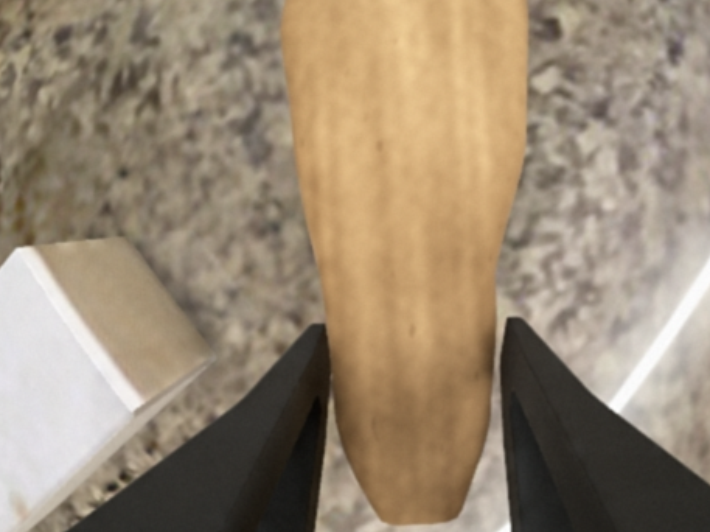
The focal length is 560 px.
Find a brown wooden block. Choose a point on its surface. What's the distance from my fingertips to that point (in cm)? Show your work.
Where the fingertips would meet: pixel (414, 343), depth: about 11.5 cm
Brown wooden block: pixel (451, 139), depth: about 9.7 cm
Ahead = object depth - fingertip depth = 9.7 - 11.5 = -1.8 cm
Right of the fingertips: about 0.6 cm
Down from the fingertips: about -3.9 cm
Straight-line distance = sqrt(ahead^2 + right^2 + down^2) = sqrt((-1.8)^2 + 0.6^2 + (-3.9)^2) = 4.3 cm
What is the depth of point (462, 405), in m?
0.101
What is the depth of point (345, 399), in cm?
10.2
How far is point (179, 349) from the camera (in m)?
0.149
